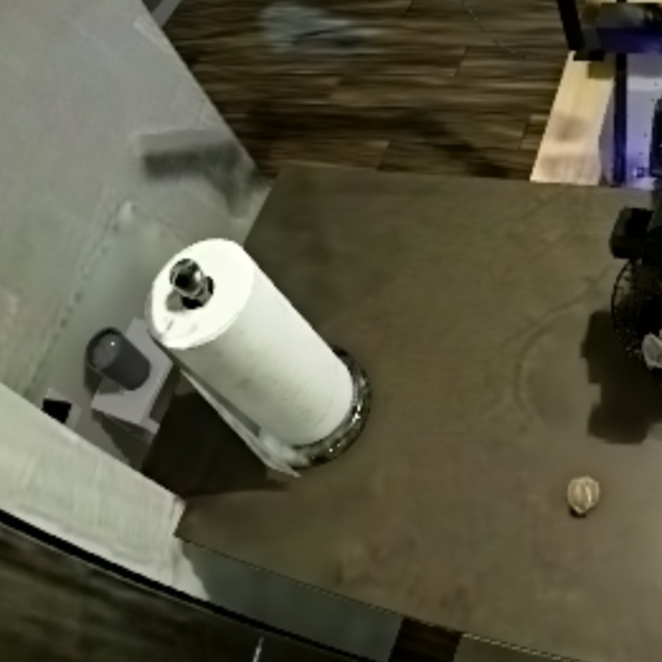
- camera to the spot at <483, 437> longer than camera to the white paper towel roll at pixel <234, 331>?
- yes
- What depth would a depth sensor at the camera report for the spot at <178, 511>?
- 1.133m
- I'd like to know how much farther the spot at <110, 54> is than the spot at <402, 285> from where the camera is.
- 0.551m
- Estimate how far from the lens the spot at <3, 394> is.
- 0.852m
